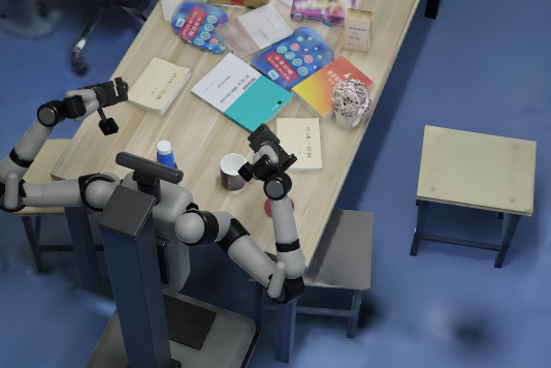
Now find how far the beige book @ x=148, y=91 is from the pink flowers @ x=357, y=96.
A) 0.7 meters B) 0.5 meters
-> A)
How far off is the pink flowers from whoever took this picture?
A) 5.6 meters B) 2.2 meters C) 3.5 meters D) 1.4 meters
-> C)
Width across the upright beige carton, please. No need to be exact.
-> 0.1 meters.
